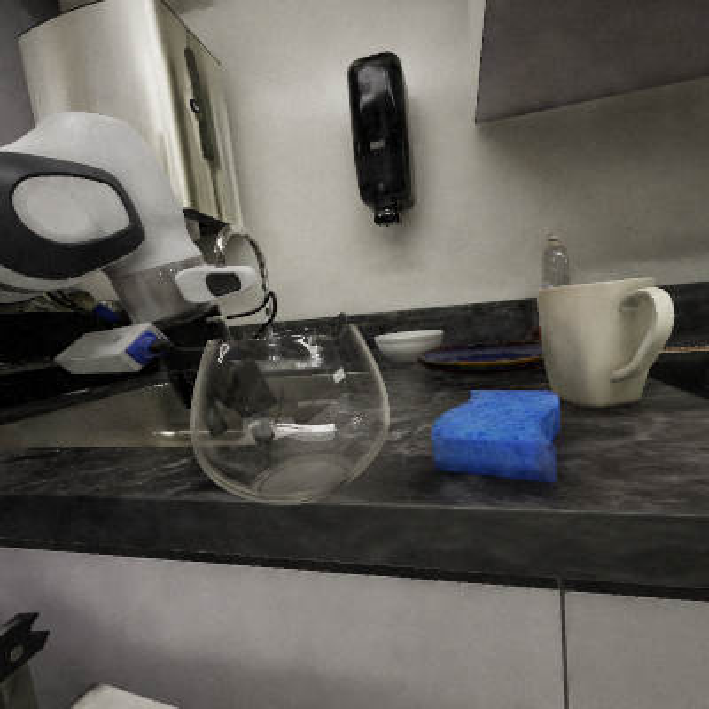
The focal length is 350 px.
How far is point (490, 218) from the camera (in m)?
0.725
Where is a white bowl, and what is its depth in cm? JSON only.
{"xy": [408, 341], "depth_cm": 64.4}
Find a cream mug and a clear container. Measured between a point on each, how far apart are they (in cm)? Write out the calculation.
Cream mug: at (612, 344), depth ≈ 29.2 cm
Clear container: at (275, 392), depth ≈ 16.8 cm
Offset across the image ≈ 24.5 cm
Depth offset = 29.2 - 16.8 = 12.4 cm
Total distance = √(offset across the image² + depth offset²) = √(24.5² + 12.4²) = 27.5 cm
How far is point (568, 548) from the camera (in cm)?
17.3
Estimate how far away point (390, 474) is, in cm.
22.6
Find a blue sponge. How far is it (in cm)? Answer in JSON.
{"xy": [472, 431], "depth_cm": 22.0}
